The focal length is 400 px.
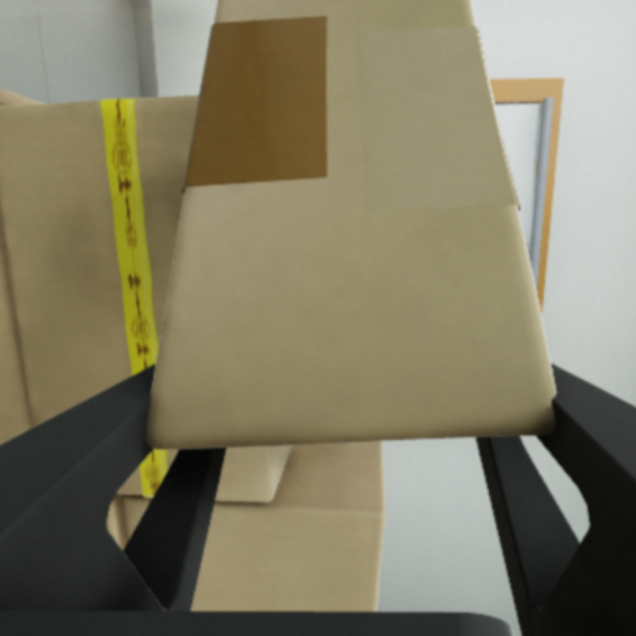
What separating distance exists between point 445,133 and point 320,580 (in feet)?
0.998

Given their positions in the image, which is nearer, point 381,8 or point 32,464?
point 32,464

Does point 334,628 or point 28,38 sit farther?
point 28,38

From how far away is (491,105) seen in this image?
0.079 m

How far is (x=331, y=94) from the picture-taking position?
84 millimetres

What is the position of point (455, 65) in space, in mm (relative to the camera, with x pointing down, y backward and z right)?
(-61, -83, 33)

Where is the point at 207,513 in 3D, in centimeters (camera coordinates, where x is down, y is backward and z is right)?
(4.3, -10.3, -2.4)

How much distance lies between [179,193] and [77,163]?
0.060 metres

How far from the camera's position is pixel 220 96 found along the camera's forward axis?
0.088 m

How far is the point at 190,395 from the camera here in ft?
0.237

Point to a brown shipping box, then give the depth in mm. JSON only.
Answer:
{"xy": [373, 119], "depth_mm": 81}

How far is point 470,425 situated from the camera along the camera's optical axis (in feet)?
0.214

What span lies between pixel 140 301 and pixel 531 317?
0.227 metres

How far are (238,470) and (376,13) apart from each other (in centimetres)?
26.3

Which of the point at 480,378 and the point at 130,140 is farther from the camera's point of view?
the point at 130,140

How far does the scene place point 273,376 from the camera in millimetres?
71

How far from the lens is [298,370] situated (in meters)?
0.071

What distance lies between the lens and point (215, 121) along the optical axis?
0.086 metres
